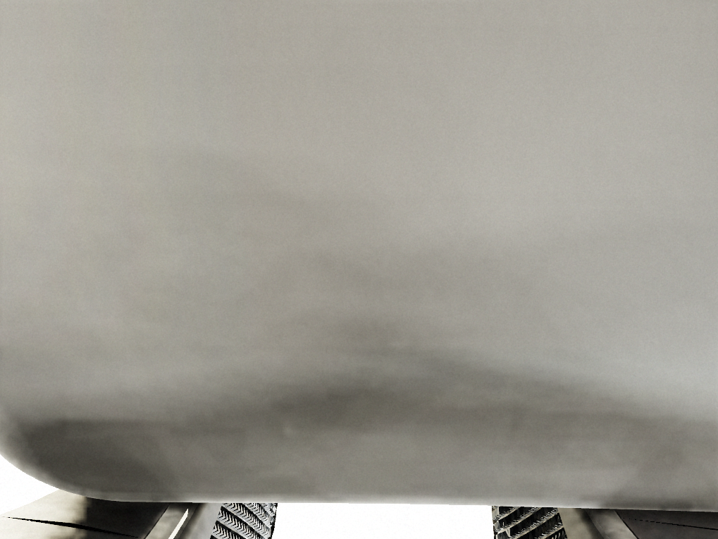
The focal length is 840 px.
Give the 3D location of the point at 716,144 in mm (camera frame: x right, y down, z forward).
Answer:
(18, -6, 43)

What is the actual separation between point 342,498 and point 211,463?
1.2 centimetres

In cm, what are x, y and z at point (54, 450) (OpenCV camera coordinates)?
(-2.5, 1.5, 6.8)

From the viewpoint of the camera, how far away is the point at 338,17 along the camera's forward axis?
38 millimetres

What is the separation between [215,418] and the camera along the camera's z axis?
6.4cm

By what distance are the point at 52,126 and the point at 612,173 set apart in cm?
2.9

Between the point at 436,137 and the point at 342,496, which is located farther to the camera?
the point at 342,496

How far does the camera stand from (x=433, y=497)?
72 millimetres

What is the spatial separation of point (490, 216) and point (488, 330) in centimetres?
1.0

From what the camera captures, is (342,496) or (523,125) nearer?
(523,125)

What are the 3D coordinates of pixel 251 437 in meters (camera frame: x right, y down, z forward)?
(-0.008, 0.013, 0.066)

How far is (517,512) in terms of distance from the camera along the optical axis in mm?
105

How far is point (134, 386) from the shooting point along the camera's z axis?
0.06m

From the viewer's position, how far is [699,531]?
7.0cm

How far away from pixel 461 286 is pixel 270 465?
0.03 m

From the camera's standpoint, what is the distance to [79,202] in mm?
48

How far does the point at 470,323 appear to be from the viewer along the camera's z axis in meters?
0.05

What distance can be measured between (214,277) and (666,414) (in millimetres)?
34

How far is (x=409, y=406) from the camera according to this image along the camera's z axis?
0.06 m
